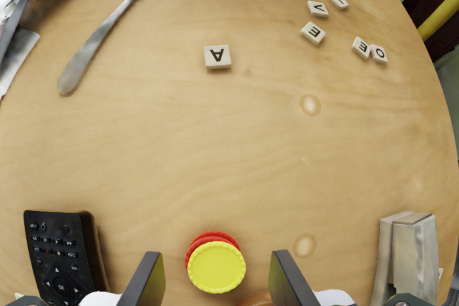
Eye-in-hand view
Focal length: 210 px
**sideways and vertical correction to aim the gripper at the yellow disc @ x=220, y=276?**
0.1 in to the right / 0.9 in down

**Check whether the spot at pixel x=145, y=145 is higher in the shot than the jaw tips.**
Yes

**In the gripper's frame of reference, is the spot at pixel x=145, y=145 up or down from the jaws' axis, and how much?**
1.9 in up

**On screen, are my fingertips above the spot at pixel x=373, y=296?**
Yes

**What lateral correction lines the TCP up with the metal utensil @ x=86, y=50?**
4.4 in to the left

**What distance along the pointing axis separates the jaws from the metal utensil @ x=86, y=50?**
About 3.0 in

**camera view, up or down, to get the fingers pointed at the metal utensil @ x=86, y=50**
Up

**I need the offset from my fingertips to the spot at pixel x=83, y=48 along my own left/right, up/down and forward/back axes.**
4.6 in to the left / 5.1 in up / 3.0 in forward

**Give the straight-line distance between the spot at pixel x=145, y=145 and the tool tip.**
About 3.5 in

